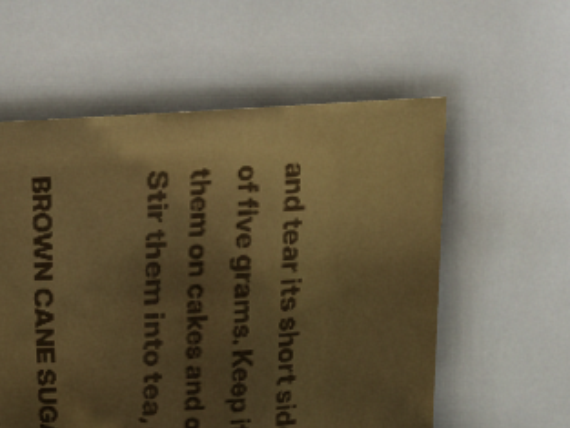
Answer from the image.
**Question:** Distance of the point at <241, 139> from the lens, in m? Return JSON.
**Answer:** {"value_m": 0.099}

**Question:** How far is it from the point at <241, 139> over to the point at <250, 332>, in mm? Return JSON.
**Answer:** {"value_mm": 16}

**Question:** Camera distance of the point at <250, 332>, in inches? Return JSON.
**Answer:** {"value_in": 4.0}

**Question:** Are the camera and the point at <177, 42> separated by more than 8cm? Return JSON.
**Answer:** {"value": true}

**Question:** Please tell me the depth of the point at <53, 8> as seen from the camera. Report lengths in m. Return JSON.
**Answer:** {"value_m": 0.112}

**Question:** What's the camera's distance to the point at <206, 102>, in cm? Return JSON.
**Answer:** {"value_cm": 11.4}

